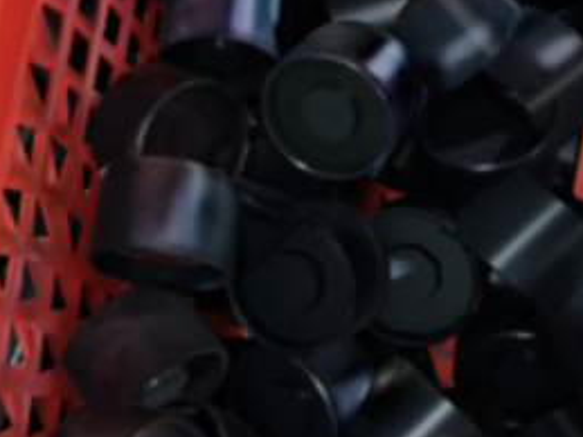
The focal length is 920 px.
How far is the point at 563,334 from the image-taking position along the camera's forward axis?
164 mm

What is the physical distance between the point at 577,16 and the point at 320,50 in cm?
5.7

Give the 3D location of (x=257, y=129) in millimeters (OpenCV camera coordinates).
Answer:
(-7, -17, 175)

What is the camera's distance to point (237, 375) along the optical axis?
17.5 centimetres

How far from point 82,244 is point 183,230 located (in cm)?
2.9

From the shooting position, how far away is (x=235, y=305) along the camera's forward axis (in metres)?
0.166

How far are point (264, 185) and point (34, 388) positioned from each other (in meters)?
0.058

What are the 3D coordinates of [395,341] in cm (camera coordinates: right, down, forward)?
(1.8, 2.1, 17.1)

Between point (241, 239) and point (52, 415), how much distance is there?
0.147 feet

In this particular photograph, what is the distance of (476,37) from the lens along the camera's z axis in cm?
16.5

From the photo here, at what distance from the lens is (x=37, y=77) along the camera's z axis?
0.160 m

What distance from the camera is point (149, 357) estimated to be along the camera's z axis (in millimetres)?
148

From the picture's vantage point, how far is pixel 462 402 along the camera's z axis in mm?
183

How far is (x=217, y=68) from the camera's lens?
180 mm

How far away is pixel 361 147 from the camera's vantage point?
0.168 m

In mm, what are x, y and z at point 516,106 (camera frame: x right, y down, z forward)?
(40, -20, 172)
